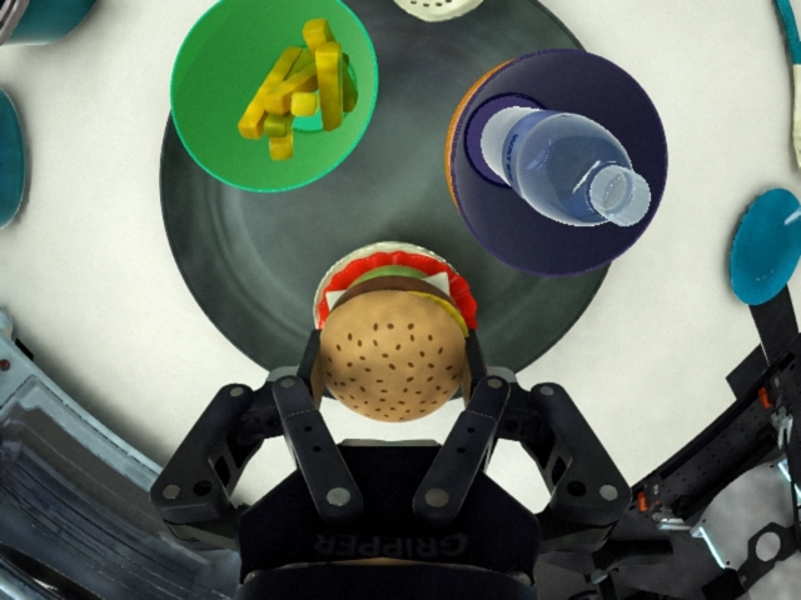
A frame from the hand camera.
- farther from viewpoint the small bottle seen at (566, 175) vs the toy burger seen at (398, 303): the toy burger
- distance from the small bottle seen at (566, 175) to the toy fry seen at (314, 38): 11.4 centimetres
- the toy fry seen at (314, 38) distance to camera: 14.0 centimetres
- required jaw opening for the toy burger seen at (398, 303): 6.2 centimetres
